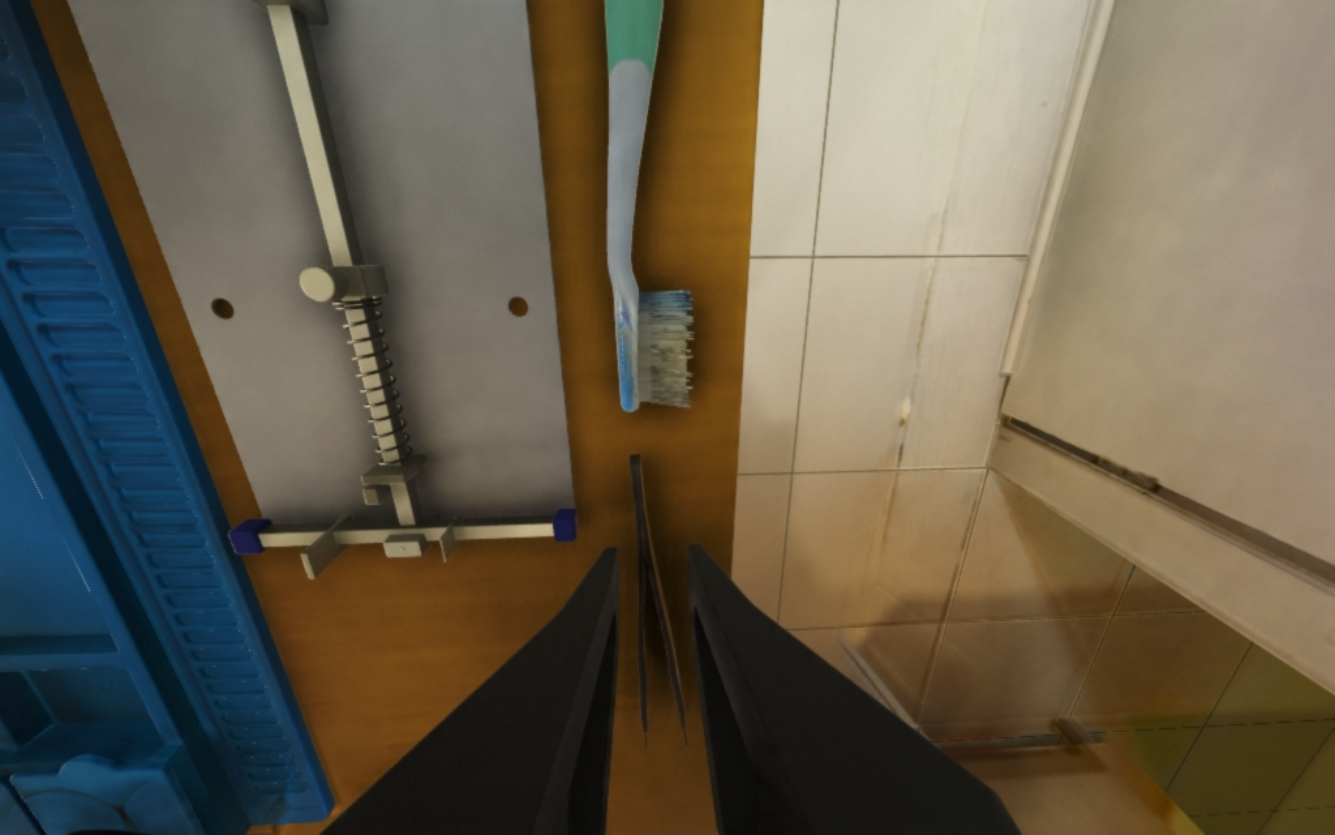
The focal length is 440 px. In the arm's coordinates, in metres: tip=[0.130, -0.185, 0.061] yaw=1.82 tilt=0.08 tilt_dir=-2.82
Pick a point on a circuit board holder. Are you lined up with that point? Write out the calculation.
Circuit board holder: pixel (415, 389)
Going straight down, the gripper lands at: (652, 535)
Offset right in the picture ≈ -0.056 m
Offset up in the picture ≈ 0.045 m
Picture right, in the arm's axes = (cos(yaw), sin(yaw)) = (cos(1.82), sin(1.82)) = (-0.247, 0.969)
Picture up, in the arm's axes = (-sin(yaw), cos(yaw)) = (-0.969, -0.247)
Move = offset right · picture right + offset up · picture up = -0.056 · (-0.247, 0.969) + 0.045 · (-0.969, -0.247) = (-0.030, -0.065) m
Goal = tip + move = (0.130, -0.185) + (-0.030, -0.065) = (0.100, -0.250) m
Distance to move = √((-0.030)² + (-0.065)²) = 0.072 m
Lined up (within 0.02 m)? 0.072 ≥ 0.02, so no
